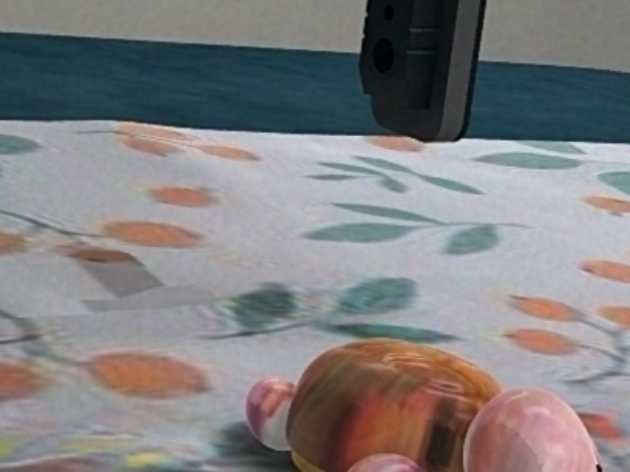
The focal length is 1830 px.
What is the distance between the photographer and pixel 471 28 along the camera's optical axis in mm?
336

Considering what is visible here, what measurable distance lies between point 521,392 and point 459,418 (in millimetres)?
14

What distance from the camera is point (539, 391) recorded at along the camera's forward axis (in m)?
0.34

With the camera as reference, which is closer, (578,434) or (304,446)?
(578,434)

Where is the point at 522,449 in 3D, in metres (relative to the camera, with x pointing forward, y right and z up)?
(0.325, 0.037, -0.038)

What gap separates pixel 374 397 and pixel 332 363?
0.061 ft

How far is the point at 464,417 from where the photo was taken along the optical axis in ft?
1.12

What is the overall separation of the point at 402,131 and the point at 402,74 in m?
0.01

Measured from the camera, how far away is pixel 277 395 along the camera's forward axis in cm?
37.0

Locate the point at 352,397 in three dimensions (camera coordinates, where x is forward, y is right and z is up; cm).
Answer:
(35.0, 0.7, -3.1)

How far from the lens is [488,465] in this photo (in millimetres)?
327

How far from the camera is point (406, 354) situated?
35.7 centimetres

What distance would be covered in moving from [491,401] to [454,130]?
0.167 ft

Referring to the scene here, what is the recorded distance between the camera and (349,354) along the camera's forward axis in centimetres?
36.3

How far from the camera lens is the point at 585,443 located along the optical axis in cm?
33.2
